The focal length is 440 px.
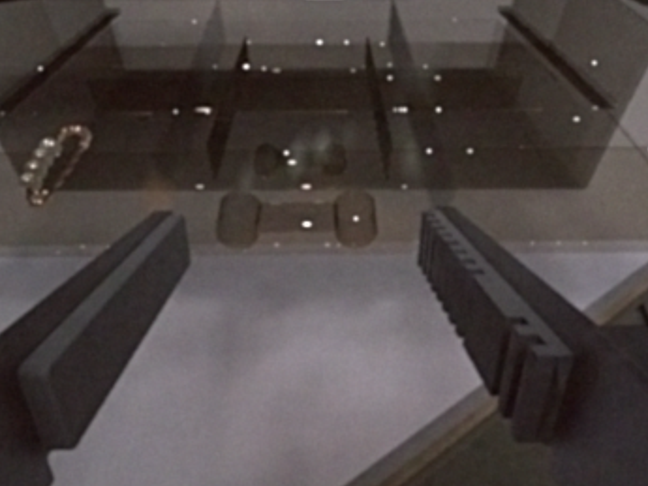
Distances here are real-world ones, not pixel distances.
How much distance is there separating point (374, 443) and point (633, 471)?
0.079m

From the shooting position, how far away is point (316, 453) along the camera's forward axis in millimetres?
105

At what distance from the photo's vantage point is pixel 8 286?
0.147 m

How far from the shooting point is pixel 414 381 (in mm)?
120

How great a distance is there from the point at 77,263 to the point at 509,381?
151 millimetres

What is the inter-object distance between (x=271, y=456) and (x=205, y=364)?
3.4cm

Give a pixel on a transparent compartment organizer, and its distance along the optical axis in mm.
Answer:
(513,87), 152 mm

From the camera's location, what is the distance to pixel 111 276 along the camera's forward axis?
0.064 m

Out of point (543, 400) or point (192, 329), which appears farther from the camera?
point (192, 329)

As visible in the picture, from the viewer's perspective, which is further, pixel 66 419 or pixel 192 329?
pixel 192 329

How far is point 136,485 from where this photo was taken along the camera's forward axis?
0.099 meters

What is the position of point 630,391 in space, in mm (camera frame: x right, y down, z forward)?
(26, 13, 37)

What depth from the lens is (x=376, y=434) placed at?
0.356 ft

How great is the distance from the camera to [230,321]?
13.6cm

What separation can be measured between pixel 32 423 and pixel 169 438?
7.0 centimetres

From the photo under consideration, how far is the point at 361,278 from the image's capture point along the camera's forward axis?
0.150m

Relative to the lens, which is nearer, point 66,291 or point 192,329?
point 66,291

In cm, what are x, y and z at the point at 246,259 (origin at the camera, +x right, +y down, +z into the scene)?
(-2.8, 0.7, 15.7)
